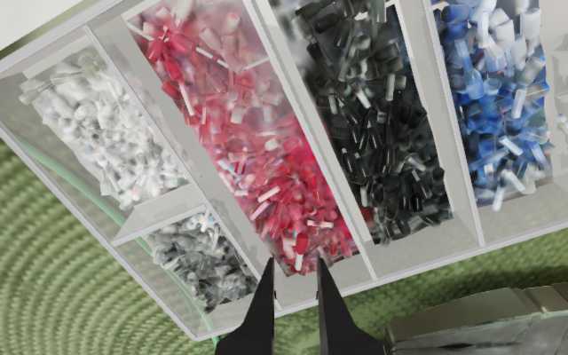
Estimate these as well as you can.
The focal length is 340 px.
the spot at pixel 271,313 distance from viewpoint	8 centimetres
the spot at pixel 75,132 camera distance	10 centimetres
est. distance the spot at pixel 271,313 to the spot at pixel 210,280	5 centimetres
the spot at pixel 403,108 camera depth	10 centimetres
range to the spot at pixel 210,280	13 centimetres
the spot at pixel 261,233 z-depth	11 centimetres
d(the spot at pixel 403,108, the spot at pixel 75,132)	10 centimetres
